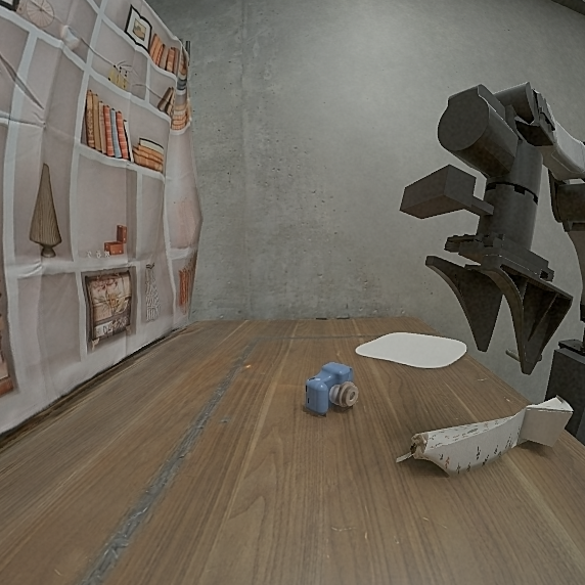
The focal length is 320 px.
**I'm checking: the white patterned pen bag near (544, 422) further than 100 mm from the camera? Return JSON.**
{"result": true}

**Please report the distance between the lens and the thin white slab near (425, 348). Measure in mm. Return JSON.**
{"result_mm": 647}

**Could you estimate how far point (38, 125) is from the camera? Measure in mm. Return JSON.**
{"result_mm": 298}

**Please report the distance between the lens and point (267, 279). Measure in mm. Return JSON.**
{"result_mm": 1025}

